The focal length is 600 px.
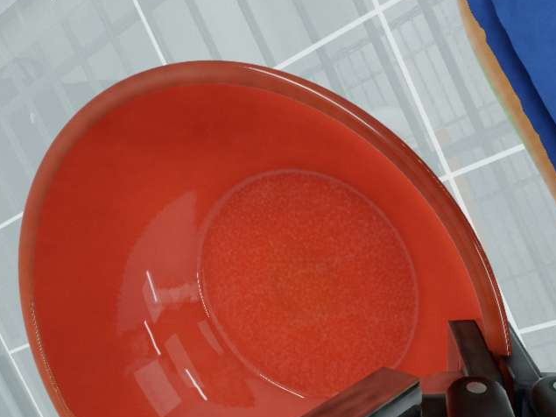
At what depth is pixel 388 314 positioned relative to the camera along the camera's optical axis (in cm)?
20.4

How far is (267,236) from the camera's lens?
22.0 cm

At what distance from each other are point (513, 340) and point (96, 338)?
0.486 feet

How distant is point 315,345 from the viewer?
0.726 feet

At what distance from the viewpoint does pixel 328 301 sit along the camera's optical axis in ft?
0.70

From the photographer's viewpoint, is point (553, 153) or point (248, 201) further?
point (248, 201)

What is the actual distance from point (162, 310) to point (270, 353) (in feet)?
0.15

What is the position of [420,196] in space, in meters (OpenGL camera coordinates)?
(0.039, 0.003, -0.158)

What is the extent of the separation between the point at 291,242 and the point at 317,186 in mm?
24

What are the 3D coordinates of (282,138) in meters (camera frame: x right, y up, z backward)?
(0.002, 0.022, -0.195)

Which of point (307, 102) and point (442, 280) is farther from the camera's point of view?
point (442, 280)

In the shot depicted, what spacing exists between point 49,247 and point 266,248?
2.85 inches

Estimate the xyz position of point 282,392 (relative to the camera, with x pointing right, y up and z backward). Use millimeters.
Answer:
(2, -71, -231)

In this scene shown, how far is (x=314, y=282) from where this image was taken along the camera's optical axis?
215 millimetres

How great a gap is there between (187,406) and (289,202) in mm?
88

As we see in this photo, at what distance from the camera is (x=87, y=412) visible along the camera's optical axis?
21.6 cm

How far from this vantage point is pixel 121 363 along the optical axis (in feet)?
0.74

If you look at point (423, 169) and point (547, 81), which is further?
point (423, 169)

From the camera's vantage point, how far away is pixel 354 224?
0.20m

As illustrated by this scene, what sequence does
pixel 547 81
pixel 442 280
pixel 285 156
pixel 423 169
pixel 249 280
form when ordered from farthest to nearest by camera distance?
pixel 249 280 > pixel 285 156 > pixel 442 280 > pixel 423 169 > pixel 547 81

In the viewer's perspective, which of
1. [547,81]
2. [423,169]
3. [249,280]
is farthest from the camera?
[249,280]

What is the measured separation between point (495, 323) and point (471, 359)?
1.0cm

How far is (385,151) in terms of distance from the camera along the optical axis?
0.453 feet
